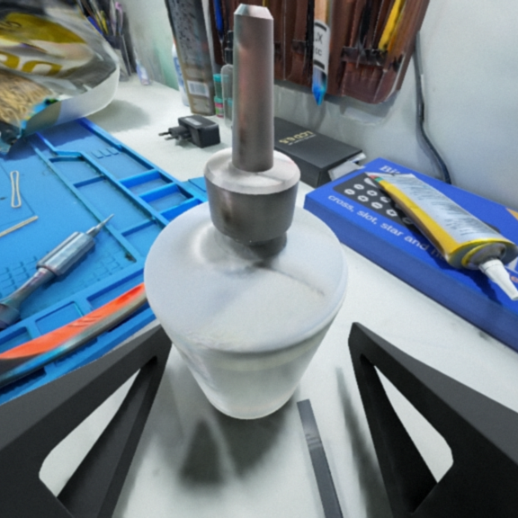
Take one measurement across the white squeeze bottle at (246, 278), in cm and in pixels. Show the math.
Actual size: about 6.2 cm
Edge pixels: (200, 204), (305, 371)
Size in pixels = sqrt((305 - 200)^2 + (371 - 204)^2) = 197 px
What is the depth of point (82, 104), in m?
0.321
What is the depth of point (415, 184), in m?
0.215
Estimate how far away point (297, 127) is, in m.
0.347
